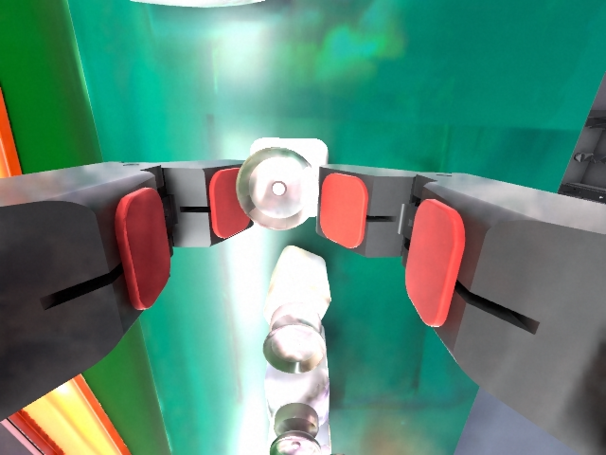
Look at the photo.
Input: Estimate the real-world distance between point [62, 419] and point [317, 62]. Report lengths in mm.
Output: 521 mm
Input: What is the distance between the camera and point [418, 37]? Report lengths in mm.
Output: 196 mm
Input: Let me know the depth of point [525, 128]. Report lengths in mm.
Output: 218 mm
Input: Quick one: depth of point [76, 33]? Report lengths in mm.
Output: 197 mm
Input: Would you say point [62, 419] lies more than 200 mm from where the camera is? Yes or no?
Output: yes
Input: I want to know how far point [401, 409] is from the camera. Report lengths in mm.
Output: 342 mm
